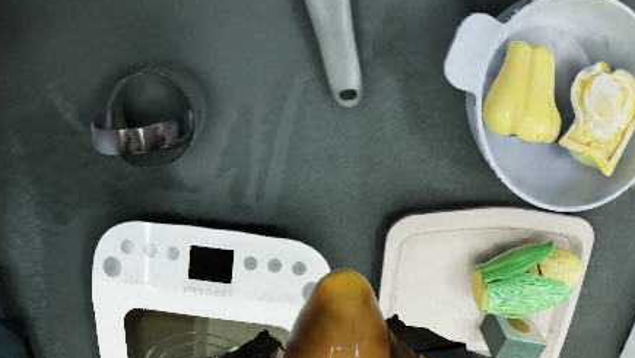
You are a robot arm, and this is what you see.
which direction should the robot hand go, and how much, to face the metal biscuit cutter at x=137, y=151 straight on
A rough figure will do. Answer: Jog 8 centimetres to the left and 3 centimetres up.
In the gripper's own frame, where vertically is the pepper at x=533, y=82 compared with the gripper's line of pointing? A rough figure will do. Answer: 6 centimetres up.
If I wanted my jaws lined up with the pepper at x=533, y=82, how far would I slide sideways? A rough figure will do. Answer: Roughly 12 centimetres to the right for the pepper at x=533, y=82.
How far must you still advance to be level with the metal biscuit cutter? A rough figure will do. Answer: About 10 centimetres along the axis.
